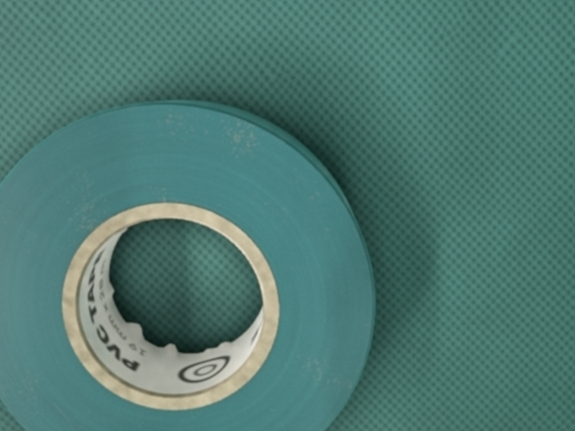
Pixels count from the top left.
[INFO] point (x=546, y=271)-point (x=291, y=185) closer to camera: Point (x=291, y=185).
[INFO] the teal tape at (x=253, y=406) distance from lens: 11.8 cm.
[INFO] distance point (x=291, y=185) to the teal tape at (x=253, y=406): 4.0 cm.
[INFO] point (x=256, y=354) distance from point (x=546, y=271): 6.2 cm.
